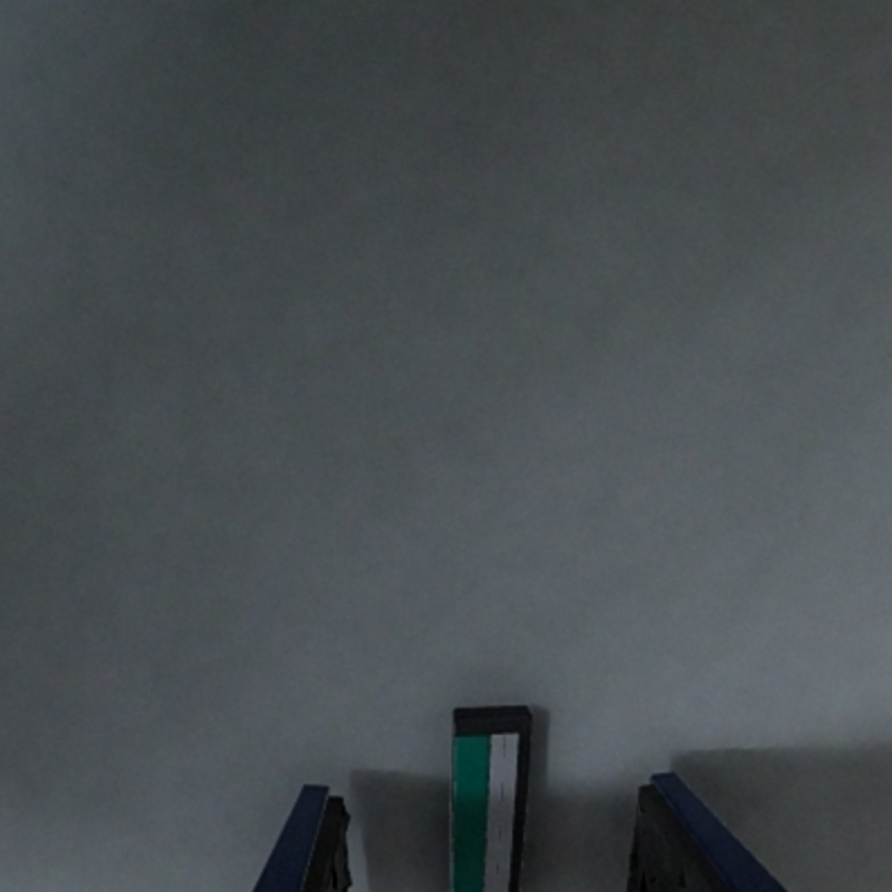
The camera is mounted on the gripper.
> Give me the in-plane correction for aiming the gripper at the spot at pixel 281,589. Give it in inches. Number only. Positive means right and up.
[-1.1, 1.6]
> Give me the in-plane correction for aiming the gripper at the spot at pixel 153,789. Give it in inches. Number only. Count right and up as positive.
[-2.0, 0.2]
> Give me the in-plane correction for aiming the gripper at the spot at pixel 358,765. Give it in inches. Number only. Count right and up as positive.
[-0.7, 0.5]
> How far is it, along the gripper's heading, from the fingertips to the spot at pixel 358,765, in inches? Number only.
0.3
